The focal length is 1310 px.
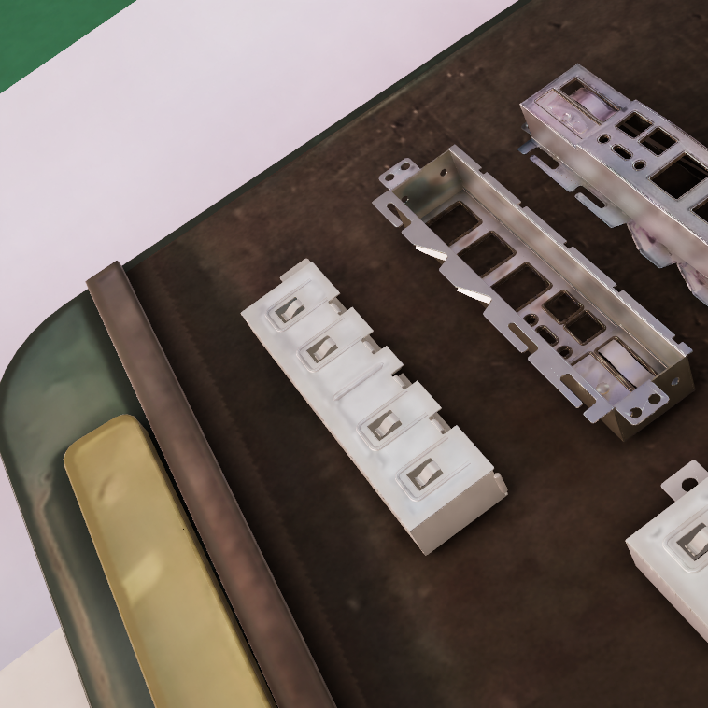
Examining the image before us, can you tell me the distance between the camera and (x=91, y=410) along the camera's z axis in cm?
46.5

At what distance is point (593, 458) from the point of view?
14.86 inches

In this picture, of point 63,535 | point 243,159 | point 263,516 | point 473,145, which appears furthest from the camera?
point 243,159

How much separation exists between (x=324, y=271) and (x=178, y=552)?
0.117m

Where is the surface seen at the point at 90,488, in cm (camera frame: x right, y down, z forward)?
(-8.7, 4.4, 43.0)

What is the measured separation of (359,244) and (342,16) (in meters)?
0.341

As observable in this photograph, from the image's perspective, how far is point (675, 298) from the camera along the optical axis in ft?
1.314

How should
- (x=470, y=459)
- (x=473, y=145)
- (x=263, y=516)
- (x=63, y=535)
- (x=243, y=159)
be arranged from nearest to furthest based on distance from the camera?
(x=470, y=459)
(x=263, y=516)
(x=63, y=535)
(x=473, y=145)
(x=243, y=159)

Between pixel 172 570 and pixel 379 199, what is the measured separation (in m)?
0.141

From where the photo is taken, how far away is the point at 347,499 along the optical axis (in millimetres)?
400

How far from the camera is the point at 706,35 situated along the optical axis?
0.464 meters

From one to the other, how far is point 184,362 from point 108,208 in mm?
299

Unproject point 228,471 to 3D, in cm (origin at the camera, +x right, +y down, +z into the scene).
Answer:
(-4.1, 3.8, 42.4)

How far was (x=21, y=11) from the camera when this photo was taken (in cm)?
203.9

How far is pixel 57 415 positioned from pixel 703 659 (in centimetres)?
24.5

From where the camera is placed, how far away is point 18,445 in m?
0.468

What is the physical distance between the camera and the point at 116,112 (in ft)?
2.603

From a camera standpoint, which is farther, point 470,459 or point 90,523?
point 90,523

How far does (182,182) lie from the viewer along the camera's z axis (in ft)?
2.382

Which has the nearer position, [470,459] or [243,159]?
[470,459]

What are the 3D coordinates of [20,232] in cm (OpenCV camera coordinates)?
(-19.2, -7.0, 75.5)

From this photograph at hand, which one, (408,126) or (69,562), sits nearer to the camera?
(69,562)

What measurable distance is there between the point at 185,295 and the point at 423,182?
0.325 ft
